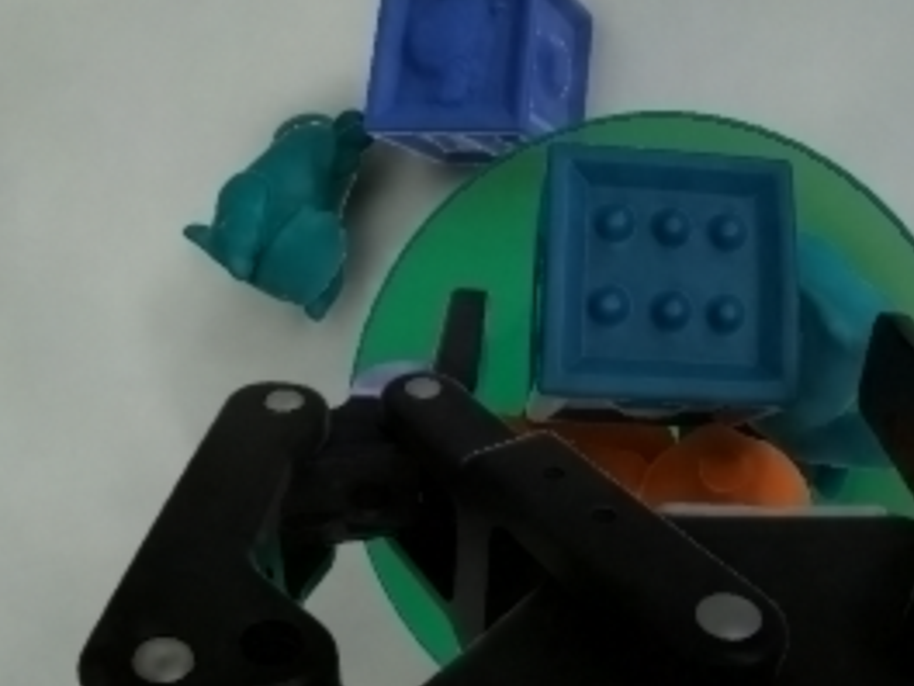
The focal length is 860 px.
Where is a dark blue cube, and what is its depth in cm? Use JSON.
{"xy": [614, 323], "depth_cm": 17.3}
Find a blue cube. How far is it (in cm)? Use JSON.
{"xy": [521, 29], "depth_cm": 23.9}
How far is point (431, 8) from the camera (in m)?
0.253
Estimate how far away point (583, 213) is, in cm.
17.9
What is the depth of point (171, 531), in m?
0.083
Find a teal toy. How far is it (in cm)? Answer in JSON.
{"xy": [275, 220], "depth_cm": 28.3}
